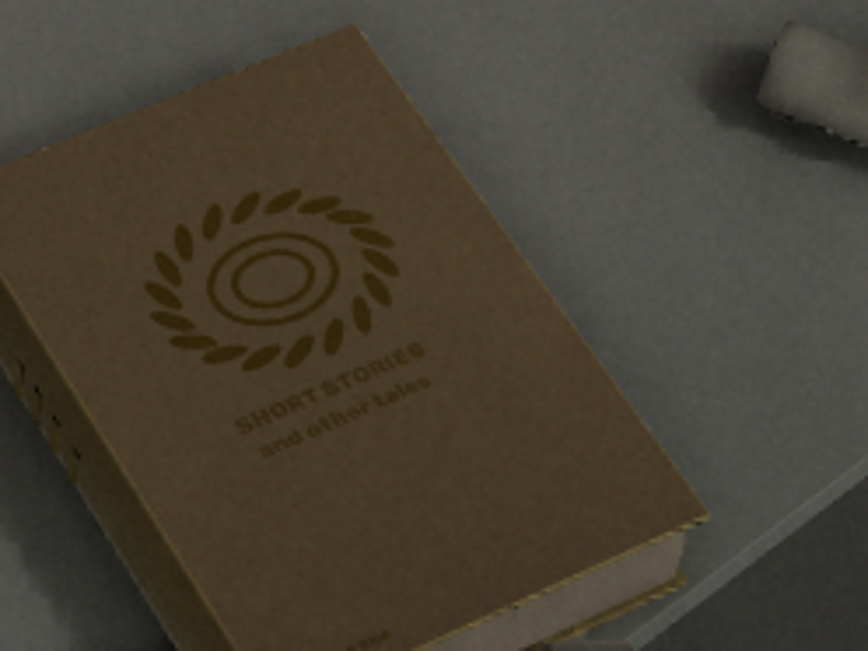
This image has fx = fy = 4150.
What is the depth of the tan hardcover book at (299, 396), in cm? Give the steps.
Physical size: about 16.5 cm
Edge pixels: (98, 523), (524, 256)
Apparent size = sqrt((524 - 98)^2 + (523 - 256)^2) = 503 px
Depth = focal length * physical size / apparent size = 4150 * 16.5 / 503 = 136.1 cm
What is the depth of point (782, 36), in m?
1.408
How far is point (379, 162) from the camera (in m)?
1.353
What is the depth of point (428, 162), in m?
1.354
